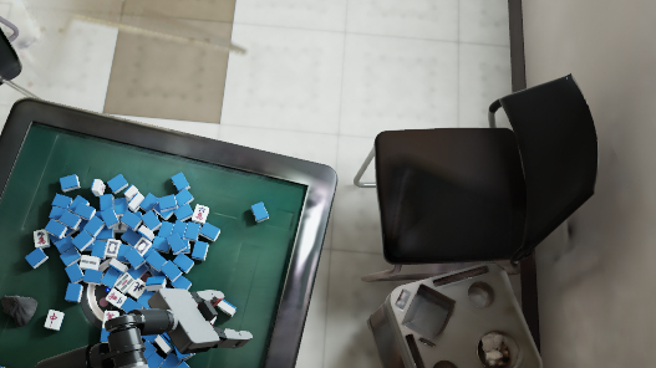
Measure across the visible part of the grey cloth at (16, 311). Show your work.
Physical span ≈ 7.7 cm
Edge pixels: (4, 311), (34, 311)
Span in pixels = 34 - 4 = 30 px
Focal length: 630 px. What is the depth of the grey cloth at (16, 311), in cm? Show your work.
Distance from the camera = focal length × physical span / span in pixels = 630 × 7.7 / 30 = 161.7 cm
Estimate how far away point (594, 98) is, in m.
1.986
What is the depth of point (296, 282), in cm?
164.0
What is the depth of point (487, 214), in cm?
202.5
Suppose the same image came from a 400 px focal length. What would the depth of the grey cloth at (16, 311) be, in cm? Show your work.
Distance from the camera = focal length × physical span / span in pixels = 400 × 7.7 / 30 = 102.7 cm
